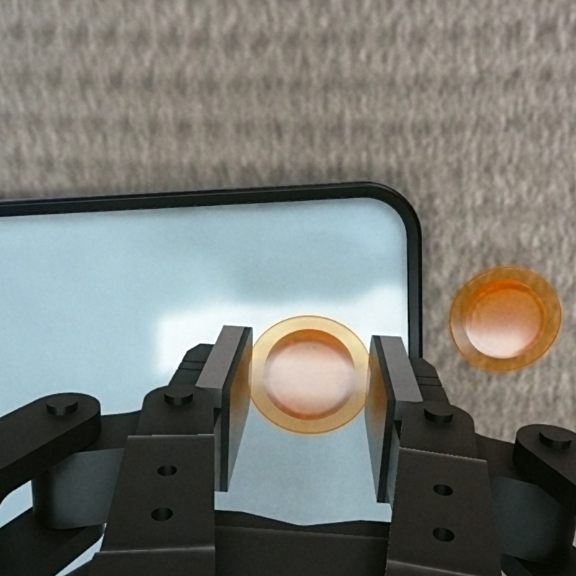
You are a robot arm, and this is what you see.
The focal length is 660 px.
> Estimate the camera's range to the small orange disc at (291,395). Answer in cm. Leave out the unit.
15.4
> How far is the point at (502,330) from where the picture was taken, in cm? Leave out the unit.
17.6
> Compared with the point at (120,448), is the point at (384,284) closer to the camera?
No.
